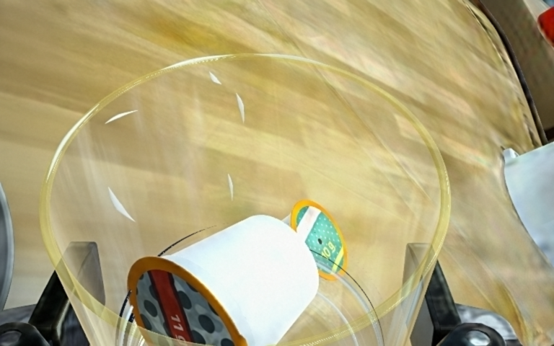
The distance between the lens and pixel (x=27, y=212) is 28.8 centimetres.
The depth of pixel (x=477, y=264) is 66.1 centimetres.
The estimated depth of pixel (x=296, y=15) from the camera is 59.8 centimetres.
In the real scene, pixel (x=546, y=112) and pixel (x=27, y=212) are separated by 118.9 centimetres, point to point.
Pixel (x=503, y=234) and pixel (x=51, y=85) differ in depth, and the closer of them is pixel (x=51, y=85).
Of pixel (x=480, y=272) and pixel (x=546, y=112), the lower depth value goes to pixel (x=480, y=272).
